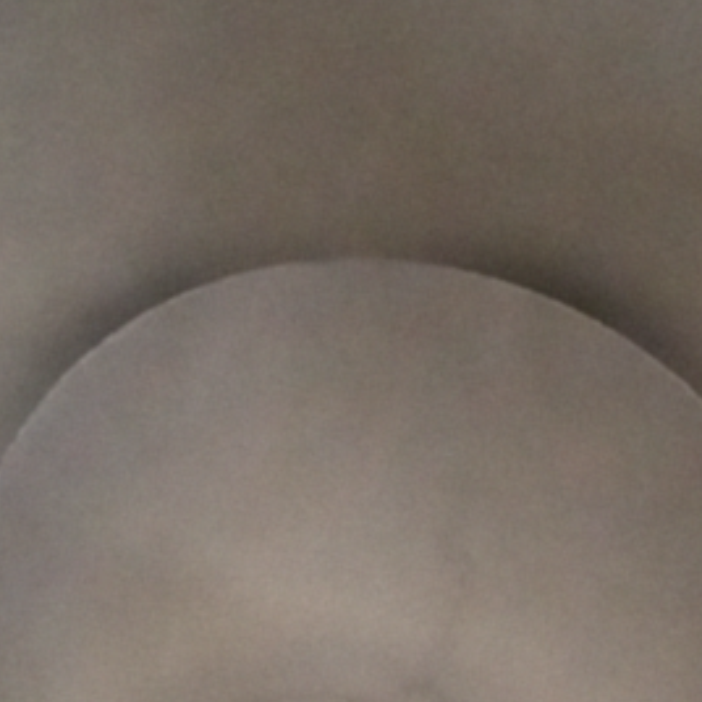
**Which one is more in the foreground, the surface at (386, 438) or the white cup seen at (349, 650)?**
The surface at (386, 438)

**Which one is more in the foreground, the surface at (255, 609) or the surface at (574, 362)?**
The surface at (574, 362)

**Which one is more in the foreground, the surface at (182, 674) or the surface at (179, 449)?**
The surface at (179, 449)

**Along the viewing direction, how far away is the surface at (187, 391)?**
About 121mm

